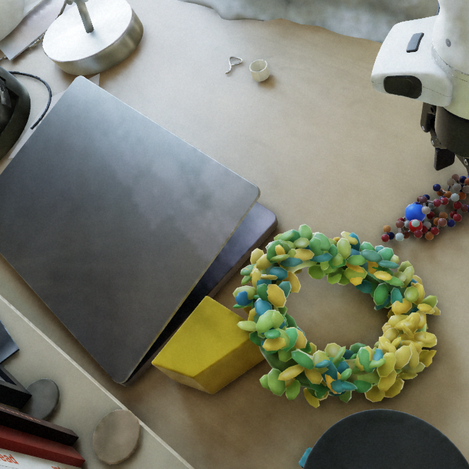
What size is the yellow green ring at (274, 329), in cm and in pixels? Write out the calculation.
Actual size ≈ 18.0 cm
Edge pixels: (237, 302), (436, 338)
Size in the image = √((436 - 237)² + (338 - 302)²) = 202 px
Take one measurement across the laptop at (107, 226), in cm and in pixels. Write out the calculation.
Actual size ≈ 24.7 cm
Edge pixels: (41, 299), (186, 141)
Size in the image = √((186 - 41)² + (299 - 141)²) = 214 px
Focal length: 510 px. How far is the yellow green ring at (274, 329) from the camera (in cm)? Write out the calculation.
Depth = focal length · actual size / size in the image = 510 · 18.0 / 202 = 45.4 cm
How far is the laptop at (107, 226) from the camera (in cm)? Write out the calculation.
Depth = focal length · actual size / size in the image = 510 · 24.7 / 214 = 58.9 cm
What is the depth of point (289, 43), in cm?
76.9
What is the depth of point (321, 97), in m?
0.694
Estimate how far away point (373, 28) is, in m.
0.742
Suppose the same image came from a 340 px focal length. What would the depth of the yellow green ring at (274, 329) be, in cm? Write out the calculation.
Depth = focal length · actual size / size in the image = 340 · 18.0 / 202 = 30.3 cm
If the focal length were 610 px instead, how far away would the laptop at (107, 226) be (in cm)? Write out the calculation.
Depth = focal length · actual size / size in the image = 610 · 24.7 / 214 = 70.4 cm
